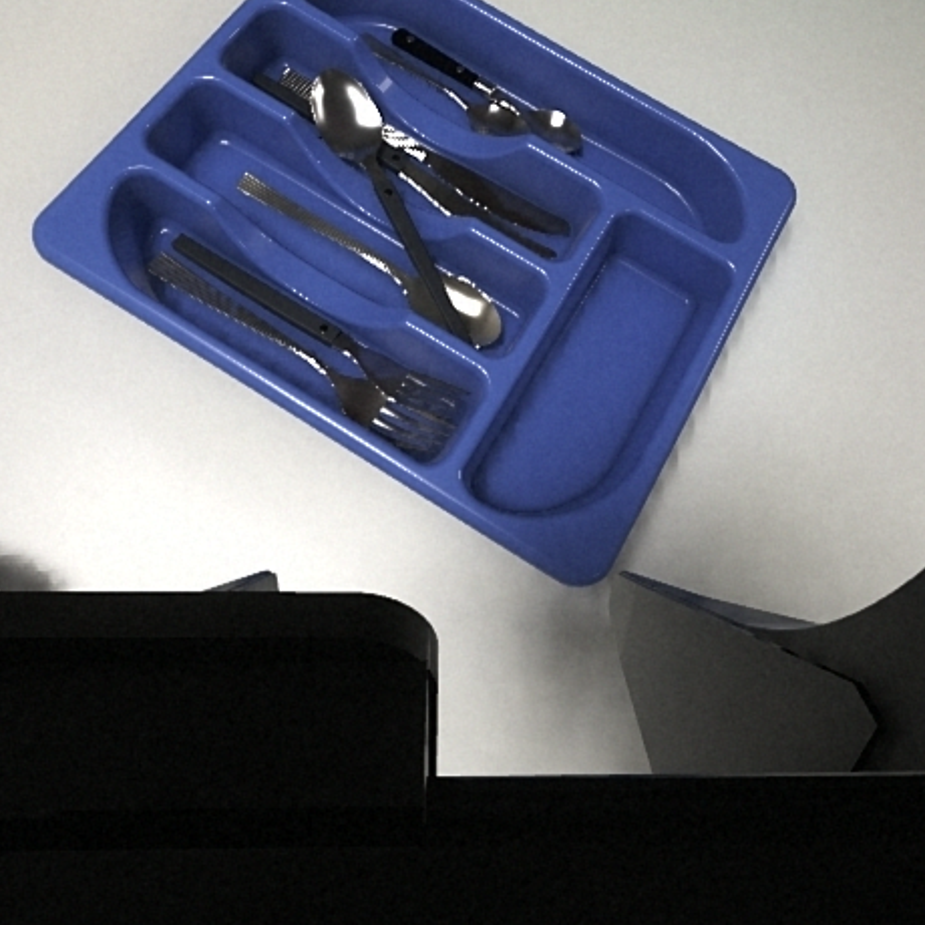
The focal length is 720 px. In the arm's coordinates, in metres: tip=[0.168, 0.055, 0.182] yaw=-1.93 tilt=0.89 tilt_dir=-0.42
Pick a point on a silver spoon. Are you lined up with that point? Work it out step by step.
Silver spoon: at (346, 135)
Where the gripper would land if lowered straight down: (411, 591)
Error right in the image ≈ -0.048 m
Error up in the image ≈ 0.270 m
Image right, in the arm's axes = (cos(yaw), sin(yaw)) = (cos(-1.93), sin(-1.93)) = (-0.352, -0.936)
Image up, in the arm's axes = (-sin(yaw), cos(yaw)) = (0.936, -0.352)
Move = error right × image right + error up × image up = -0.048 × (-0.352, -0.936) + 0.270 × (0.936, -0.352) = (0.270, -0.050) m
Goal = tip + move = (0.168, 0.055) + (0.270, -0.050) = (0.438, 0.005) m
Length of the move = √(0.270² + (-0.050)²) = 0.275 m
Lined up (within 0.02 m)? 0.275 ≥ 0.02, so no
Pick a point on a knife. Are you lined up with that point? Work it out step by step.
Knife: at (547, 222)
Where the gripper would land if lowered straight down: (411, 591)
Error right in the image ≈ 0.081 m
Error up in the image ≈ 0.224 m
Image right, in the arm's axes = (cos(yaw), sin(yaw)) = (cos(-1.93), sin(-1.93)) = (-0.352, -0.936)
Image up, in the arm's axes = (-sin(yaw), cos(yaw)) = (0.936, -0.352)
Move = error right × image right + error up × image up = 0.081 × (-0.352, -0.936) + 0.224 × (0.936, -0.352) = (0.181, -0.155) m
Goal = tip + move = (0.168, 0.055) + (0.181, -0.155) = (0.349, -0.100) m
Length of the move = √(0.181² + (-0.155)²) = 0.238 m
Lined up (within 0.02 m)? 0.238 ≥ 0.02, so no
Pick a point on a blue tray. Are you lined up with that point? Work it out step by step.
Blue tray: at (636, 356)
Where the gripper would land if lowered straight down: (411, 591)
Error right in the image ≈ 0.133 m
Error up in the image ≈ 0.137 m
Image right, in the arm's axes = (cos(yaw), sin(yaw)) = (cos(-1.93), sin(-1.93)) = (-0.352, -0.936)
Image up, in the arm's axes = (-sin(yaw), cos(yaw)) = (0.936, -0.352)
Move = error right × image right + error up × image up = 0.133 × (-0.352, -0.936) + 0.137 × (0.936, -0.352) = (0.081, -0.173) m
Goal = tip + move = (0.168, 0.055) + (0.081, -0.173) = (0.249, -0.118) m
Length of the move = √(0.081² + (-0.173)²) = 0.191 m
Lined up (within 0.02 m)? 0.191 ≥ 0.02, so no
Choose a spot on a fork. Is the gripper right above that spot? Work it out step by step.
Fork: at (366, 397)
Where the gripper would land if lowered straight down: (411, 591)
Error right in the image ≈ -0.028 m
Error up in the image ≈ 0.106 m
Image right, in the arm's axes = (cos(yaw), sin(yaw)) = (cos(-1.93), sin(-1.93)) = (-0.352, -0.936)
Image up, in the arm's axes = (-sin(yaw), cos(yaw)) = (0.936, -0.352)
Move = error right × image right + error up × image up = -0.028 × (-0.352, -0.936) + 0.106 × (0.936, -0.352) = (0.109, -0.011) m
Goal = tip + move = (0.168, 0.055) + (0.109, -0.011) = (0.277, 0.044) m
Length of the move = √(0.109² + (-0.011)²) = 0.110 m
Lined up (within 0.02 m)? 0.110 ≥ 0.02, so no
